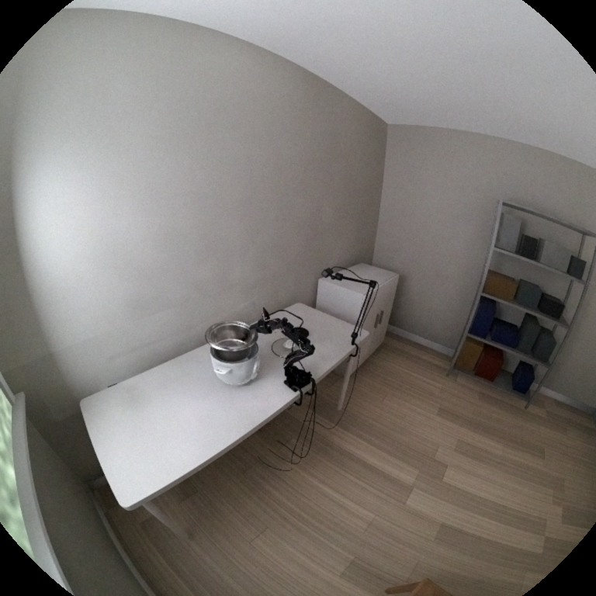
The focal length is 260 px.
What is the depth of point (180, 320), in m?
1.25
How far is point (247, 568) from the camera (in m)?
0.76
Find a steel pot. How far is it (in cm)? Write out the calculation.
Position in the image: (234, 338)
Endpoints: (206, 341), (255, 341)
Apparent span = 255 - 206 = 49 px
Physical span: about 20.4 cm
Depth = focal length * physical span / apparent span = 260 * 20.4 / 49 = 108.2 cm
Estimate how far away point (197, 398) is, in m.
1.00
